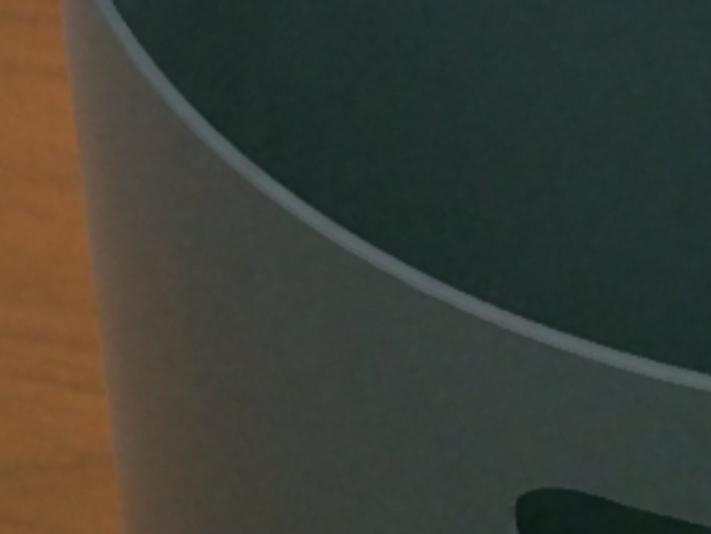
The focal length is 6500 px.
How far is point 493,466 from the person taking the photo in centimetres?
73.1

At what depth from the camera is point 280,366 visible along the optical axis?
0.749 meters

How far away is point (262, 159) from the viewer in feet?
2.952

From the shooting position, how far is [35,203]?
1.176 meters

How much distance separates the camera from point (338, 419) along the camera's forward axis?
2.446 ft

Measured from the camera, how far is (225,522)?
0.784 meters

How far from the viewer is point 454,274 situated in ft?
3.111

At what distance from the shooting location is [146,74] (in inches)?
29.31

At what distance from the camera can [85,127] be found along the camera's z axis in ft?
2.571

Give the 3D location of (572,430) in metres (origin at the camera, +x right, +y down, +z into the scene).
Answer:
(0.024, 0.018, 0.720)
